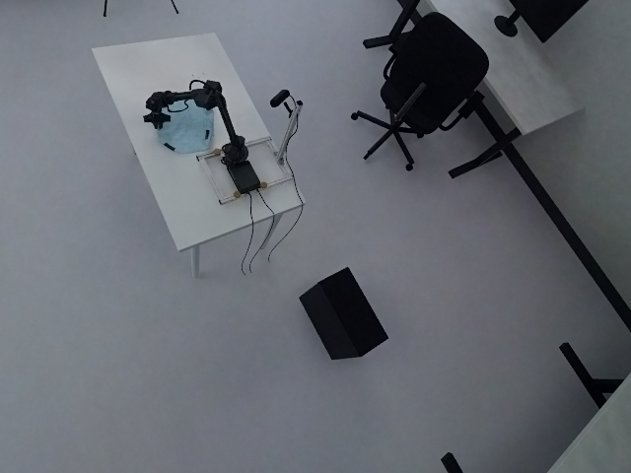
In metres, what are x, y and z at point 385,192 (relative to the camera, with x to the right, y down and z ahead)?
(0.521, -0.329, 2.650)

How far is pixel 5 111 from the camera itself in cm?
203.6

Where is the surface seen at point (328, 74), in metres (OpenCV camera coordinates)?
(0.110, -1.334, 2.906)

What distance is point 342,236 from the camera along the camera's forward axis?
7.900ft

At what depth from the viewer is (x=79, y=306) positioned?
5.925ft

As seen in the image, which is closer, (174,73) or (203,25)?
(174,73)

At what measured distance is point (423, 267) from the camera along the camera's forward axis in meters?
2.517

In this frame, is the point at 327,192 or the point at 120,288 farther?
the point at 327,192

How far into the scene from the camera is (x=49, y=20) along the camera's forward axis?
7.625 feet

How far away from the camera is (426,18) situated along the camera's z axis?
5.829ft

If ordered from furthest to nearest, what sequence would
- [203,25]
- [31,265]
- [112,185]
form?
[203,25] → [112,185] → [31,265]

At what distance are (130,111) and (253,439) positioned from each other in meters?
1.677

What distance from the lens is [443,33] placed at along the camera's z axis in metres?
1.777

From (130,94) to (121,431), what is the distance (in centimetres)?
154.8

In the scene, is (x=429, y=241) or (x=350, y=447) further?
(x=429, y=241)

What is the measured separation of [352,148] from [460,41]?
3.587 ft

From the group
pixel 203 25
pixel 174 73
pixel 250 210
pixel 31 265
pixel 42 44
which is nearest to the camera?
pixel 250 210

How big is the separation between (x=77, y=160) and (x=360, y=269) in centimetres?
184.1

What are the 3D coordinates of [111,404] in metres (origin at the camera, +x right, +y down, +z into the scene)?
(-0.982, 0.811, 1.704)

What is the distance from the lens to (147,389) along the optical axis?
5.801 ft

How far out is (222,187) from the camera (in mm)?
1478

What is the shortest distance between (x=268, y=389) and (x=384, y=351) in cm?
74.8

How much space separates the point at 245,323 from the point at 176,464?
728mm
